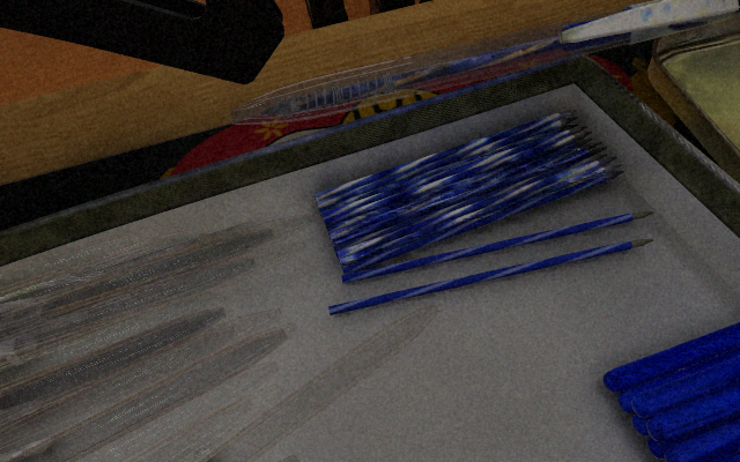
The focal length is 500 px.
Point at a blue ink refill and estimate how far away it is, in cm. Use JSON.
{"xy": [380, 272], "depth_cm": 18.1}
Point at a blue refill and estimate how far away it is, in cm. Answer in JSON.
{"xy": [465, 229], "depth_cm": 18.8}
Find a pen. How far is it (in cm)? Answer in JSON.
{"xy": [350, 95], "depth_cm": 11.7}
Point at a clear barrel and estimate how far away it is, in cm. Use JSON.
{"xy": [320, 399], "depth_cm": 14.9}
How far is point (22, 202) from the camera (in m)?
0.230
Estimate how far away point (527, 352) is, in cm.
16.0
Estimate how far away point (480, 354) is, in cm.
16.2
